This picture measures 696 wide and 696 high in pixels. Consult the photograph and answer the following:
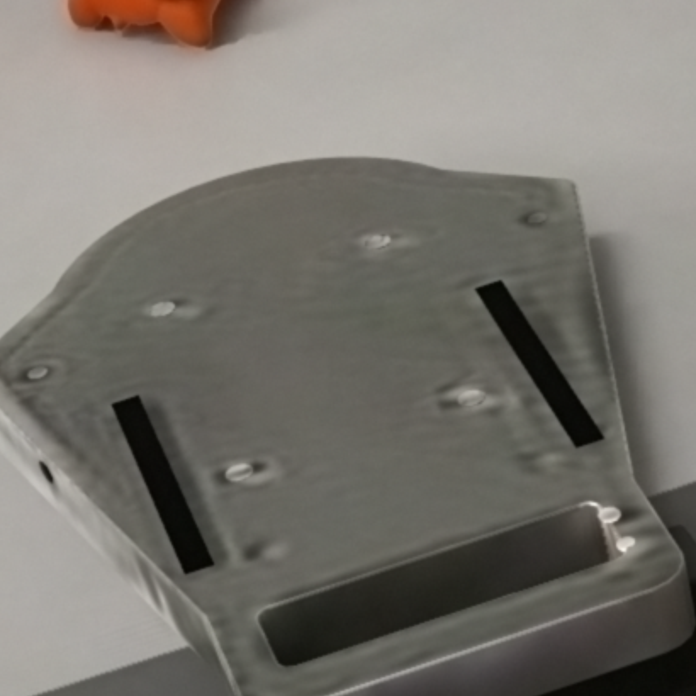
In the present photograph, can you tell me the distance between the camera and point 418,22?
1.319 m

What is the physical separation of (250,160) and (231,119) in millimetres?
31

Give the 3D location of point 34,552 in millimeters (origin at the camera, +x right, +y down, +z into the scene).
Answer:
(-89, 58, 1090)

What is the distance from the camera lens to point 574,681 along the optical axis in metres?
0.987

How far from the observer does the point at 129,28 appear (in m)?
1.360

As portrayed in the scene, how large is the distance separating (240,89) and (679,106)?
0.526 feet

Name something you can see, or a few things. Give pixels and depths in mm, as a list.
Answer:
- grey metal plate (282, 460): 1065 mm

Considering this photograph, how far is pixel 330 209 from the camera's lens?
1.179 meters

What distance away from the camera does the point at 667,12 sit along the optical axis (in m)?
1.290

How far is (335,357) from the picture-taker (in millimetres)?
1106

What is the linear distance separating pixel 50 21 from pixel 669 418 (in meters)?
0.380

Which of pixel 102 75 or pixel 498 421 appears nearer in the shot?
pixel 498 421

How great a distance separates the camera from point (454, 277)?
113.0cm

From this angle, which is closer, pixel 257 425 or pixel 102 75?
pixel 257 425

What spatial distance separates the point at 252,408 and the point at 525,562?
0.109 m

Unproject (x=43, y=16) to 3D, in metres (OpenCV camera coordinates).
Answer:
(-0.110, -0.120, 1.382)

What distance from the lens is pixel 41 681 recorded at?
40.80 inches
